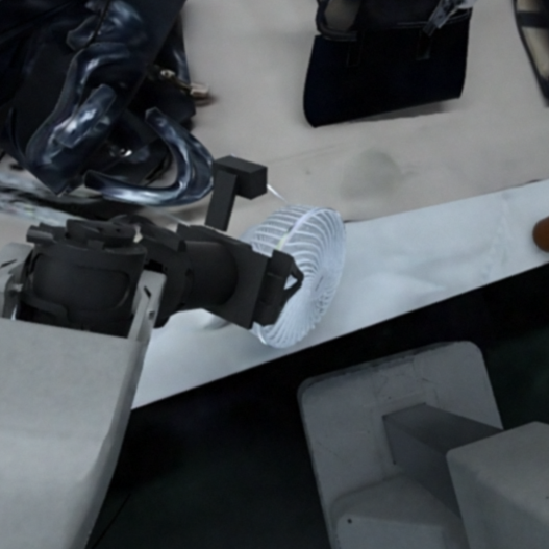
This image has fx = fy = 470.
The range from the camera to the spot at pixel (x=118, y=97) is 25.5 inches.
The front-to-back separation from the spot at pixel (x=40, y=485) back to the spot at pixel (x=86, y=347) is 1.5 inches.
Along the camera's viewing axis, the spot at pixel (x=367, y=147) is 29.6 inches out.
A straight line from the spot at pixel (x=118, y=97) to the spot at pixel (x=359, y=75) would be 13.2 inches long.
